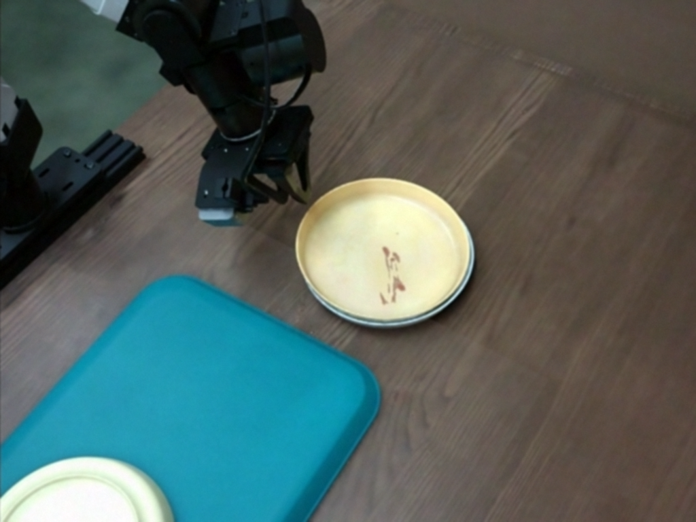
<question>is the camera less than 60 centimeters away from the spot at pixel (499, 41)
Yes or no?</question>
<answer>No</answer>
<question>Work out how far the spot at pixel (373, 16) is from the camera's viewpoint. (Unit: centimeters) Tell me briefly.</question>
<answer>Roughly 121.6 centimeters from the viewpoint.</answer>
<question>What depth would a depth sensor at the camera report for the spot at pixel (151, 331) (centimeters)? Tell me briefly.</question>
<answer>Around 90.7 centimeters.</answer>
<question>I'm trying to figure out if the spot at pixel (273, 48) or the spot at pixel (666, 340) is closer to the camera. Which? Tell me briefly.</question>
<answer>The spot at pixel (273, 48), it seems.</answer>
<question>Which sits closer to the camera, the spot at pixel (546, 19) or the spot at pixel (5, 520), in this frame? Tell me briefly.</question>
<answer>The spot at pixel (5, 520) is in front.</answer>
